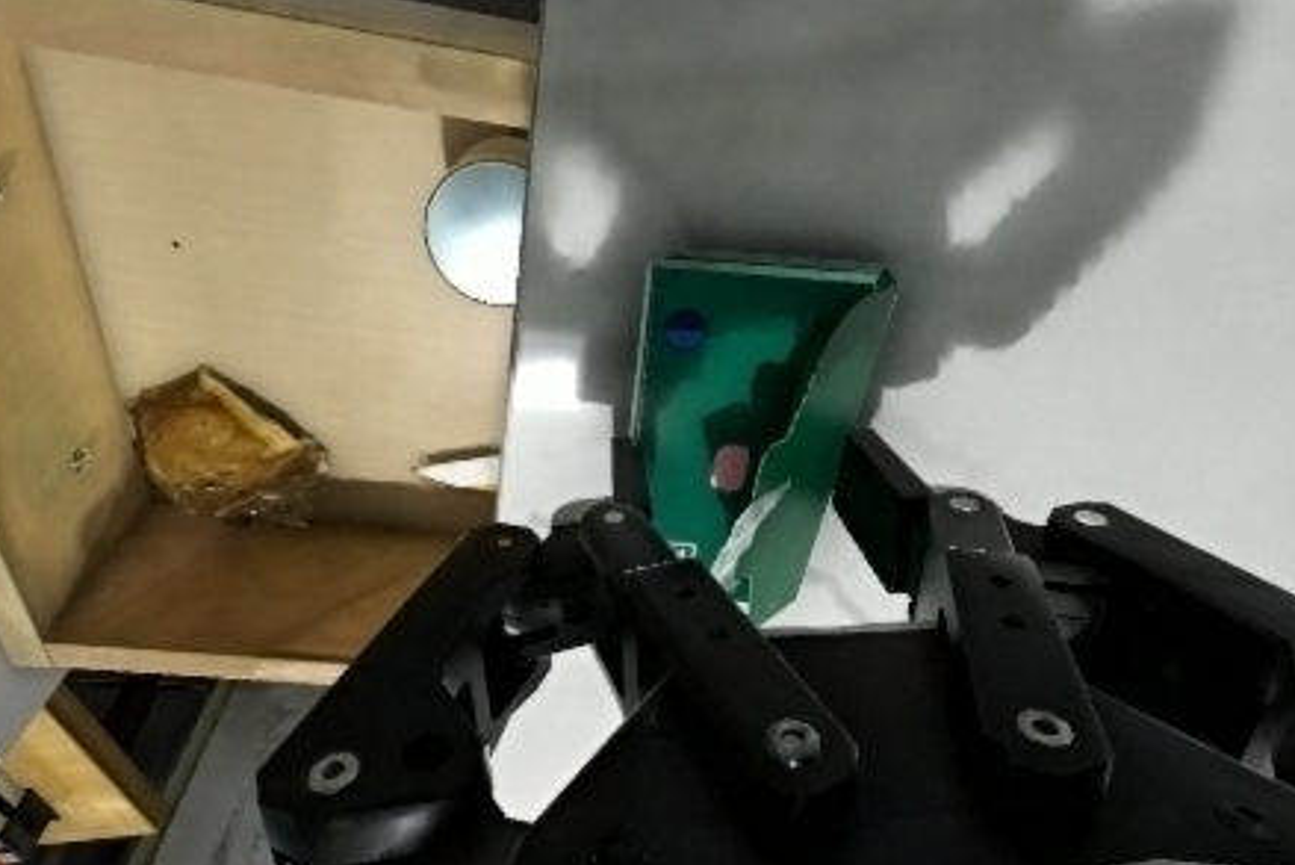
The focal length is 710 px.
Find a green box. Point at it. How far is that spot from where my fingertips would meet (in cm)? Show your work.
Where the fingertips would meet: pixel (738, 466), depth ≈ 16.9 cm
Green box: pixel (703, 402), depth ≈ 15.0 cm
Forward = object depth − fingertip depth = 15.0 − 16.9 = -1.9 cm
Right of the fingertips ≈ -1.0 cm
Down from the fingertips ≈ -1.3 cm
Distance = √(forward² + right² + down²) = √((-1.9)² + (-1.0)² + (-1.3)²) = 2.5 cm
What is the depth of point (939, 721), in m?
0.081
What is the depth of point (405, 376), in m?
0.371
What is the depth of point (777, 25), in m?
0.122
